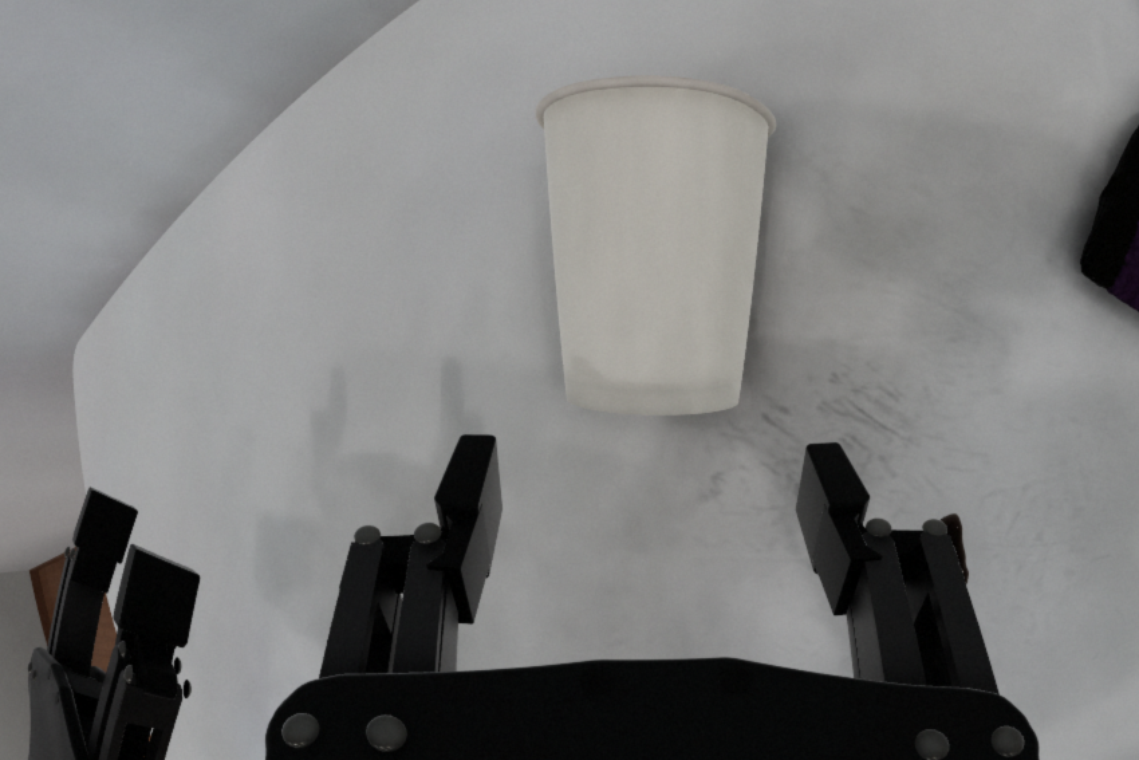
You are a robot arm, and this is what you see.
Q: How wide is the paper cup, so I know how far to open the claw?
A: 2.2 inches
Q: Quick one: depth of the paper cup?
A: 5.9 inches
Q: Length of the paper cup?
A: 3.3 inches
